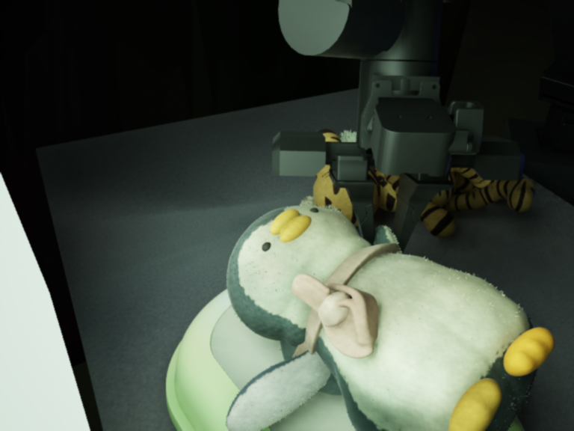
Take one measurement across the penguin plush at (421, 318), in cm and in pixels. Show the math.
Actual size ≈ 18.5 cm
Edge pixels: (239, 318), (528, 318)
Apparent size = 528 − 239 = 289 px
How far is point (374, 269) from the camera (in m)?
0.35
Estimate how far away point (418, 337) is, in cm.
30.0
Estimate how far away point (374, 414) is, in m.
0.31
